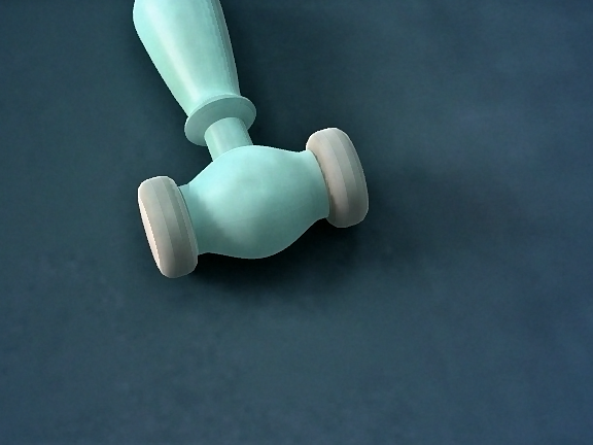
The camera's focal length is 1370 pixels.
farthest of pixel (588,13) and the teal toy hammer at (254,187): pixel (588,13)
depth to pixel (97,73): 51.3 cm
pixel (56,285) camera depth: 47.1 cm
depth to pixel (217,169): 45.5 cm
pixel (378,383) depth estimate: 45.5 cm
